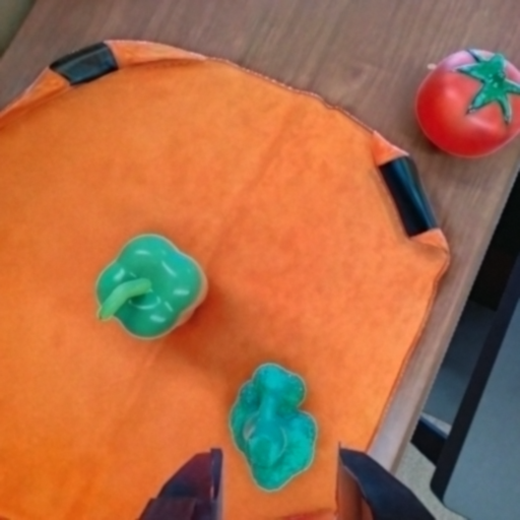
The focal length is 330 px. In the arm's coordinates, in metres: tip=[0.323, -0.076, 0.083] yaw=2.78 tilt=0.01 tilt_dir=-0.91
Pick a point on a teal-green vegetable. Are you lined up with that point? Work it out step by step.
Teal-green vegetable: pixel (266, 408)
Going straight down, the gripper lands at: (274, 457)
Error right in the picture ≈ -0.003 m
Error up in the picture ≈ 0.014 m
Picture right, in the arm's axes = (cos(yaw), sin(yaw)) = (cos(2.78), sin(2.78)) = (-0.935, 0.354)
Picture up, in the arm's axes = (-sin(yaw), cos(yaw)) = (-0.354, -0.935)
Move = error right · picture right + error up · picture up = -0.003 · (-0.935, 0.354) + 0.014 · (-0.354, -0.935) = (-0.002, -0.014) m
New position = tip + move = (0.323, -0.076) + (-0.002, -0.014) = (0.321, -0.090) m
Distance to move = √((-0.002)² + (-0.014)²) = 0.014 m
Lined up (within 0.02 m)? 0.014 < 0.02, so yes
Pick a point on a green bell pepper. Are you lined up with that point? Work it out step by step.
Green bell pepper: pixel (164, 281)
Going straight down, the gripper lands at: (274, 457)
Error right in the picture ≈ -0.049 m
Error up in the picture ≈ 0.076 m
Picture right, in the arm's axes = (cos(yaw), sin(yaw)) = (cos(2.78), sin(2.78)) = (-0.935, 0.354)
Picture up, in the arm's axes = (-sin(yaw), cos(yaw)) = (-0.354, -0.935)
Move = error right · picture right + error up · picture up = -0.049 · (-0.935, 0.354) + 0.076 · (-0.354, -0.935) = (0.019, -0.088) m
New position = tip + move = (0.323, -0.076) + (0.019, -0.088) = (0.342, -0.164) m
Distance to move = √(0.019² + (-0.088)²) = 0.090 m
Lined up (within 0.02 m)? 0.090 ≥ 0.02, so no
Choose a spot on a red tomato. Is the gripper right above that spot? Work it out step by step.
Red tomato: pixel (467, 112)
Going straight down, the gripper lands at: (274, 457)
Error right in the picture ≈ 0.102 m
Error up in the picture ≈ 0.164 m
Picture right, in the arm's axes = (cos(yaw), sin(yaw)) = (cos(2.78), sin(2.78)) = (-0.935, 0.354)
Picture up, in the arm's axes = (-sin(yaw), cos(yaw)) = (-0.354, -0.935)
Move = error right · picture right + error up · picture up = 0.102 · (-0.935, 0.354) + 0.164 · (-0.354, -0.935) = (-0.153, -0.117) m
New position = tip + move = (0.323, -0.076) + (-0.153, -0.117) = (0.170, -0.193) m
Distance to move = √((-0.153)² + (-0.117)²) = 0.193 m
Lined up (within 0.02 m)? 0.193 ≥ 0.02, so no
